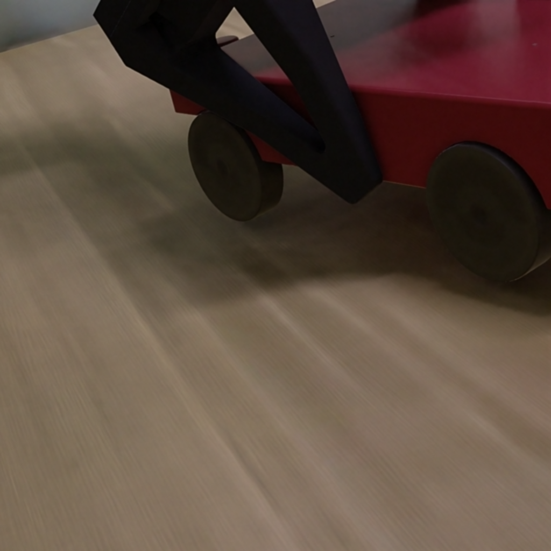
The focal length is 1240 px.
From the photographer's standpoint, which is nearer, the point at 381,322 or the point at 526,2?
the point at 381,322

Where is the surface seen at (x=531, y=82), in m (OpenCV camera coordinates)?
(0.056, -0.042, 0.271)

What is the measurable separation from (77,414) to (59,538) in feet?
0.16

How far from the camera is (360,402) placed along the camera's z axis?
26.6cm

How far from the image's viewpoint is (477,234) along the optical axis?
286mm

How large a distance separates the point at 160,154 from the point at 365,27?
0.12 metres

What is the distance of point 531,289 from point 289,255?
76 millimetres

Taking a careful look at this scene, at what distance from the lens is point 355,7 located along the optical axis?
38.2 cm

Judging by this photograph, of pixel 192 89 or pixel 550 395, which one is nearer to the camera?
pixel 550 395

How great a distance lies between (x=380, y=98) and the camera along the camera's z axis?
0.966 ft

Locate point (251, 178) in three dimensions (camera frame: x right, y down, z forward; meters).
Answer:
(-0.007, -0.027, 0.349)

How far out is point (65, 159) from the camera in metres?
0.47

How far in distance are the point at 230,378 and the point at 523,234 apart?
75 millimetres

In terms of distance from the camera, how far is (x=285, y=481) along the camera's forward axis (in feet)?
0.80

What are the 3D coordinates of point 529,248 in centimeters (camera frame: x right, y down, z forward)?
(5.6, -0.6, 27.5)

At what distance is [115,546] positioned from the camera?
237 mm

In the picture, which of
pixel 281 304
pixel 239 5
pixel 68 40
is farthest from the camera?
pixel 68 40

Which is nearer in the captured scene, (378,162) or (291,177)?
(378,162)

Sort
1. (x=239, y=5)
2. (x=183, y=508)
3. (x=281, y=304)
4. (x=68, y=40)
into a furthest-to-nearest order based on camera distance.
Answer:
(x=68, y=40), (x=281, y=304), (x=239, y=5), (x=183, y=508)

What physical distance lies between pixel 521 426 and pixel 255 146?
0.13m

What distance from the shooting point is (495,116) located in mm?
268

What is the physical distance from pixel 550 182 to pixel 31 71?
41.4 cm

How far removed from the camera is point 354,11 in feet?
1.24
